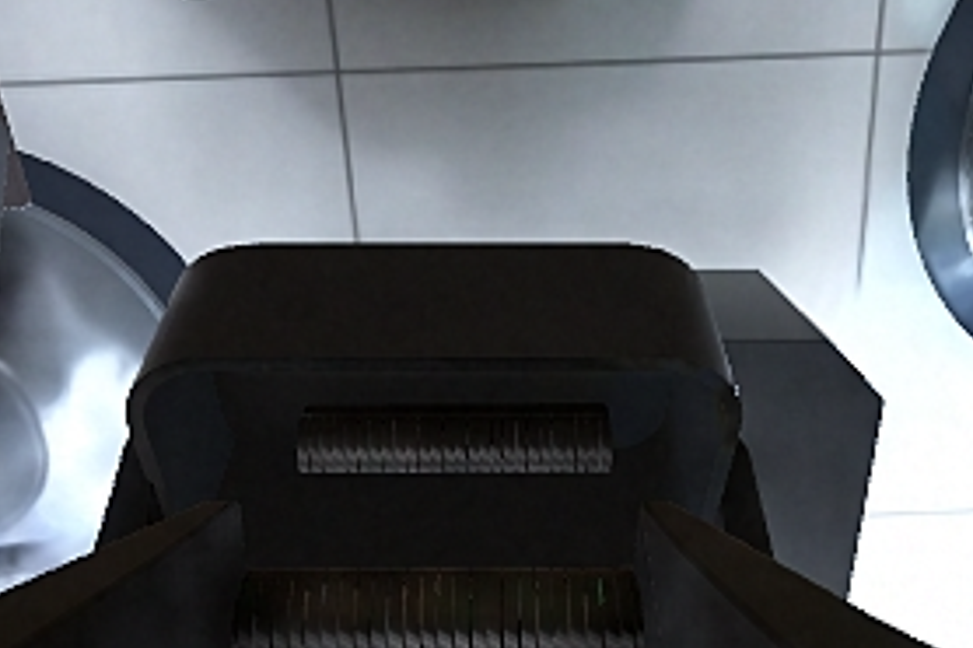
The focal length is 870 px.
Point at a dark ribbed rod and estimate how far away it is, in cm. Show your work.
Location: (365, 597)
Edges: (235, 614), (643, 614)
Size in pixels = 643 - 235 = 408 px
True size ~ 3.5 cm
Distance = focal length * true size / size in pixels = 870 * 3.5 / 408 = 7.5 cm
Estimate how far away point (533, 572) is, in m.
0.08
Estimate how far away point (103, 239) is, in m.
0.99
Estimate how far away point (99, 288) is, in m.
0.99
